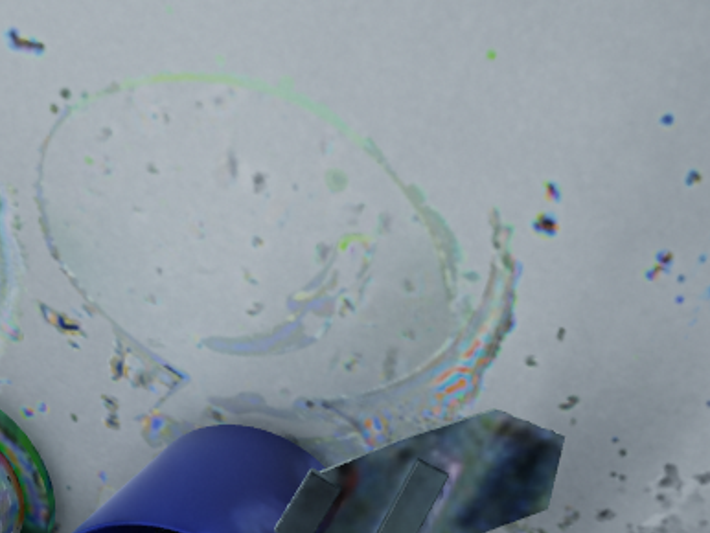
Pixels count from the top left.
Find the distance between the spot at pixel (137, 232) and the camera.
228 mm.
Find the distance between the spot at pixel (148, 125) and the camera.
218 mm.
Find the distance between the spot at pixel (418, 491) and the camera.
135 mm.
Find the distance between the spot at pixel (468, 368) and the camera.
217 mm.
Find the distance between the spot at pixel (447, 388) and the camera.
220 mm.
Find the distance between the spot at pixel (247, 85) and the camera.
209 mm.
